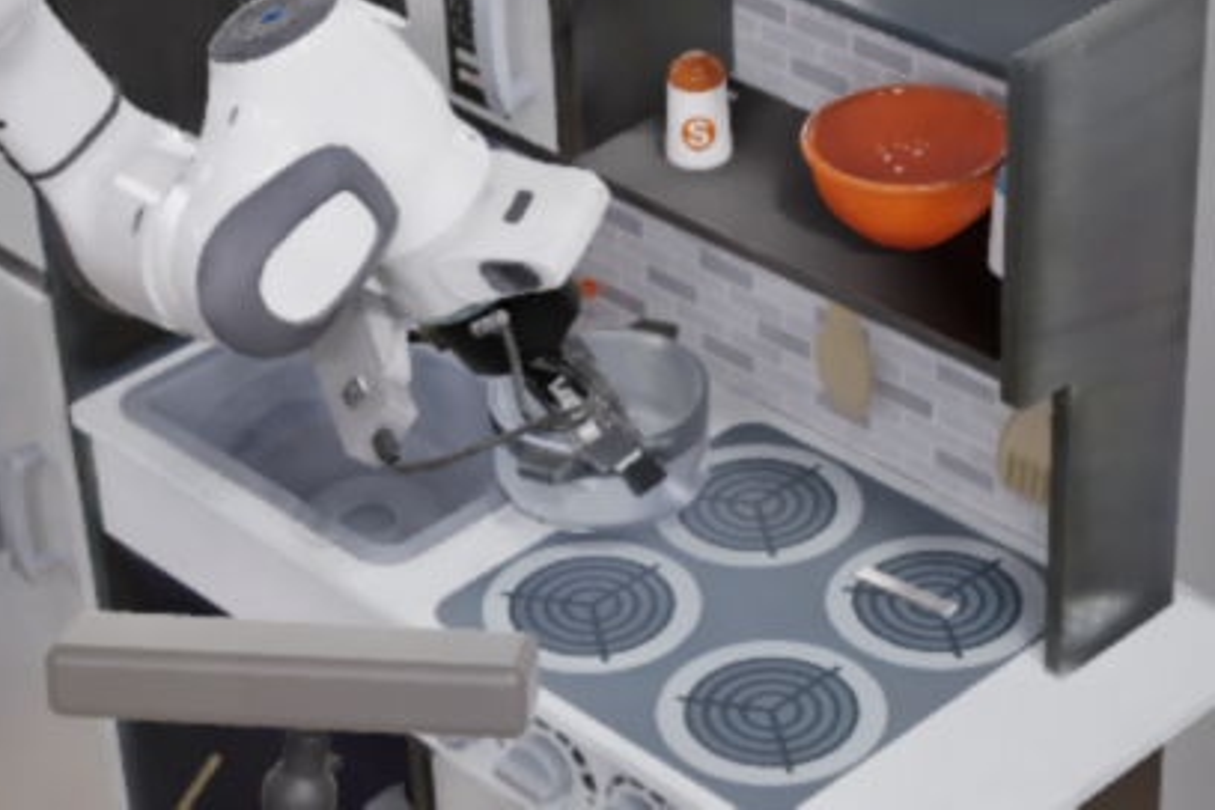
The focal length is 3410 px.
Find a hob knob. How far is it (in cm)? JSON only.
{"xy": [537, 763], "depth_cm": 179.6}
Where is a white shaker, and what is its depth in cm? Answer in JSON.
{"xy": [701, 144], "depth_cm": 179.1}
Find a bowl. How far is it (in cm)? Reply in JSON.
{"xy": [879, 156], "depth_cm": 176.0}
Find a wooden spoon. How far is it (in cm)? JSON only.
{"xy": [847, 394], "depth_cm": 191.2}
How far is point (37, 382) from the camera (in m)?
2.050
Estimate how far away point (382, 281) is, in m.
1.711
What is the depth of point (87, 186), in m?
1.694
